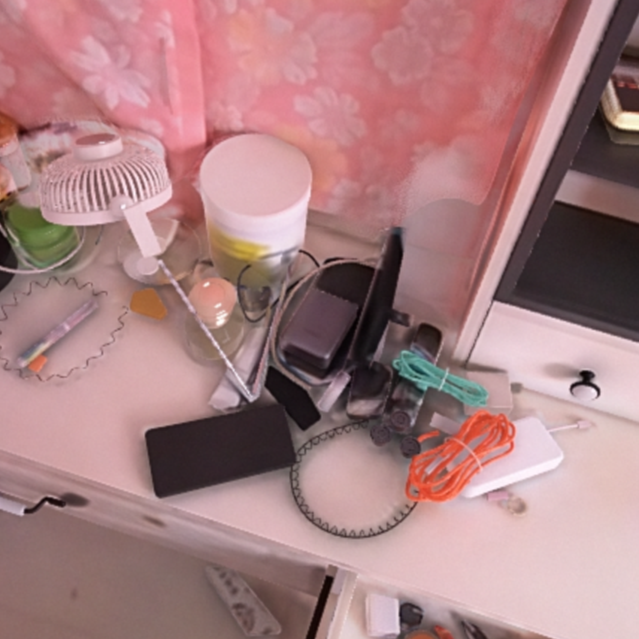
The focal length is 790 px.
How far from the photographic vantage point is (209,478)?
2.535ft

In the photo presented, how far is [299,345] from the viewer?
2.660ft

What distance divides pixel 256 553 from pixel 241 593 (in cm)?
64.8

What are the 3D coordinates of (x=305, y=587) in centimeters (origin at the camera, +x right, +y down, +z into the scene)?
(-1.5, 29.2, 86.8)

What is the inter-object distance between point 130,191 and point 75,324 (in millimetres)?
164

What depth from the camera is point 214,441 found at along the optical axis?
0.79 meters

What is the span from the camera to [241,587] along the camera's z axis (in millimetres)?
1423

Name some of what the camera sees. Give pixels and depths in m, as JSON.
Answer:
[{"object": "white canister", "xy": [256, 169], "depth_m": 0.831}, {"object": "shelf unit small drawer", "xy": [605, 362], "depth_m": 0.780}]

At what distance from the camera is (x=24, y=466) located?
0.82 meters

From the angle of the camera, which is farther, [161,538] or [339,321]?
[161,538]

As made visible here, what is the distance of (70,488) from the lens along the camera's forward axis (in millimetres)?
838

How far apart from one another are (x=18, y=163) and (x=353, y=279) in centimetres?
41.3

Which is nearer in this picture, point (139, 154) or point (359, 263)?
point (139, 154)

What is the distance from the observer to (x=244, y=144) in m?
0.85

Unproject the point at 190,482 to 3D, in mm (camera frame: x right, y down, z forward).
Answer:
(-124, 157, 769)

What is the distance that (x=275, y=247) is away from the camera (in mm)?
847

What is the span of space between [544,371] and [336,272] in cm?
25.1

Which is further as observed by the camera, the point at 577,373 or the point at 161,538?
the point at 161,538
